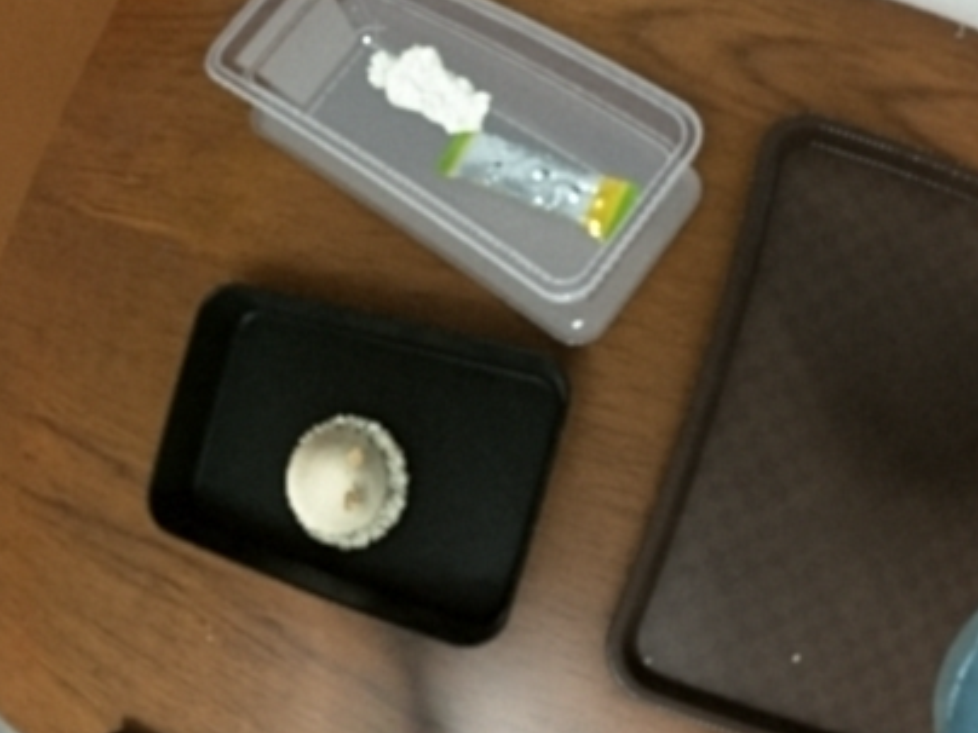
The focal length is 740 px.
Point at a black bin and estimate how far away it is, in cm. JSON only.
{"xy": [289, 347], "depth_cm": 54.0}
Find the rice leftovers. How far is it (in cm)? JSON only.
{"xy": [318, 453], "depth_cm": 50.3}
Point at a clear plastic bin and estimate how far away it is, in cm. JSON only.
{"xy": [645, 129], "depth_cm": 40.4}
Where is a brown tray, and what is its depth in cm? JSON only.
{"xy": [969, 419], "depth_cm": 39.2}
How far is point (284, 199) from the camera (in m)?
0.564
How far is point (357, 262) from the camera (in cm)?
53.7
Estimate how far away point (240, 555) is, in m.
0.493
